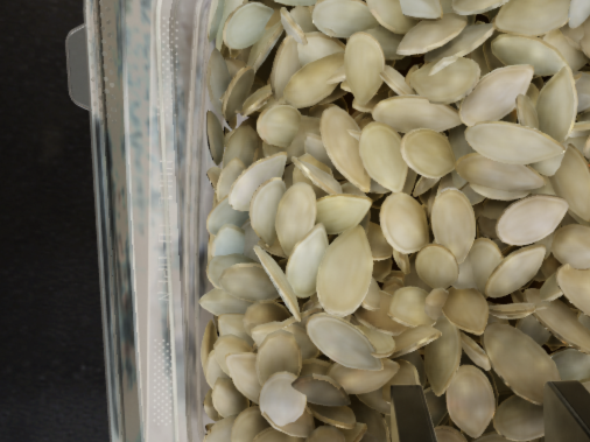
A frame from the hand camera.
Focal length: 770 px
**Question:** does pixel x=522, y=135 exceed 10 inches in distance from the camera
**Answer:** no

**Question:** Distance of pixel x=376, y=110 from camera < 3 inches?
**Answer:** no

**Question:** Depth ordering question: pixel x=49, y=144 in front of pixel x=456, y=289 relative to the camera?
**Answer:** no

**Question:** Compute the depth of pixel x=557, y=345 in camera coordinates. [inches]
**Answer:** around 7.3 inches

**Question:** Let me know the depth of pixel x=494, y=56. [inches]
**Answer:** around 6.7 inches

